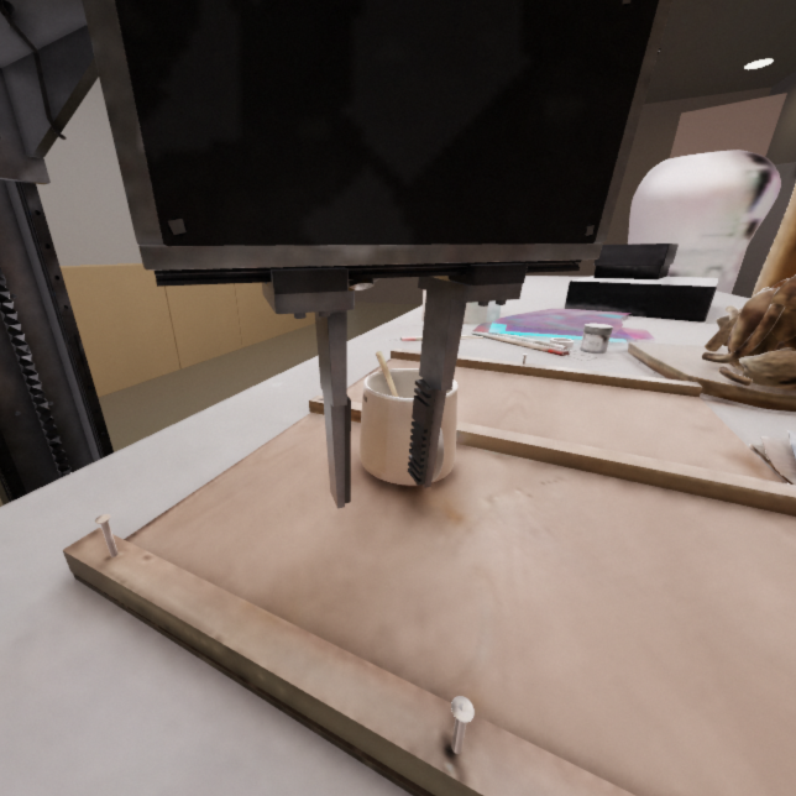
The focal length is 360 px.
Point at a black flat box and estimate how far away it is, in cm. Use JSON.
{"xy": [695, 308], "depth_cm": 101.6}
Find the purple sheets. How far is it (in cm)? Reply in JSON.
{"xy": [522, 323], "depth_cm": 98.3}
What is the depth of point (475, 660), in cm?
18.0
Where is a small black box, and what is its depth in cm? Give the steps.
Position in the image: (626, 260)
Edge pixels: (635, 243), (635, 279)
Span in pixels = 279 − 243 = 36 px
Physical span ≈ 11.6 cm
Depth = focal length × physical span ÷ span in pixels = 360 × 11.6 ÷ 36 = 116.0 cm
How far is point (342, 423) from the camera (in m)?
0.151
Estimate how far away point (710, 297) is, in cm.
99.0
